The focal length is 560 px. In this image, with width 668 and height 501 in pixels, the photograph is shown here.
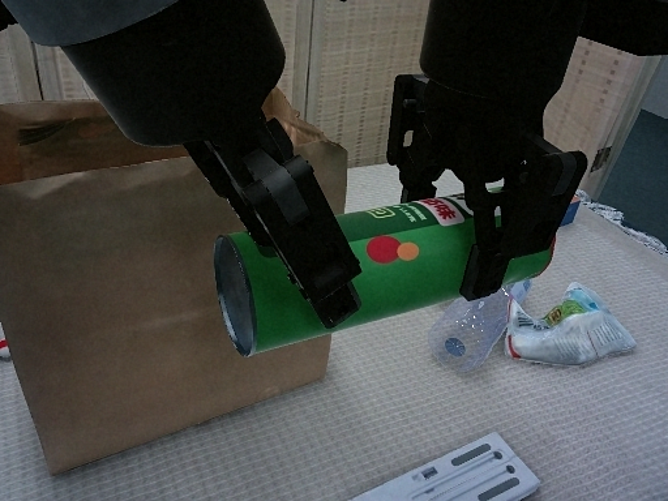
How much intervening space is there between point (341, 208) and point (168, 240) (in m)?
0.148

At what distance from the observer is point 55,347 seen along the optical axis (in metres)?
0.416

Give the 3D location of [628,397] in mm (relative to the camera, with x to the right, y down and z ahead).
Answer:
(331, 165, 629)

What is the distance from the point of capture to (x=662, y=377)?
2.170ft

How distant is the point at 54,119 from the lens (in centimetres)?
46.1

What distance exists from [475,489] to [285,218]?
1.296ft

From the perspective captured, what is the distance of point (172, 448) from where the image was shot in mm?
518

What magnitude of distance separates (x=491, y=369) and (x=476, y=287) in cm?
35.2

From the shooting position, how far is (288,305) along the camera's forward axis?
28.0 centimetres

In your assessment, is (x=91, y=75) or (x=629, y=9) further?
(x=629, y=9)

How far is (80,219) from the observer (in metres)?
0.377

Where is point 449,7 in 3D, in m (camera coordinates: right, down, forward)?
(0.054, -0.114, 0.261)

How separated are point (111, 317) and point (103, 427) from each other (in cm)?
11.3

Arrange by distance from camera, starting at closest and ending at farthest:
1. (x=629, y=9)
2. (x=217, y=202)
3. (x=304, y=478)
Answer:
(x=629, y=9), (x=217, y=202), (x=304, y=478)

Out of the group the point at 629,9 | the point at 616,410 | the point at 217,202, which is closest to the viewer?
the point at 629,9

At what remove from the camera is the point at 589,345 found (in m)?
0.669

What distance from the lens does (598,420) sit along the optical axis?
23.43 inches

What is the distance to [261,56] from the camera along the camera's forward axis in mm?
205

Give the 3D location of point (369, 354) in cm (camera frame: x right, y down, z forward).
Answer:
(4.1, 12.0, 64.6)

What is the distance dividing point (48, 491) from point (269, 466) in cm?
18.6

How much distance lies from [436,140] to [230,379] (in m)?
0.312

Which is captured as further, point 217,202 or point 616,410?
point 616,410

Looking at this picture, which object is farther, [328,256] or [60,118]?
[60,118]
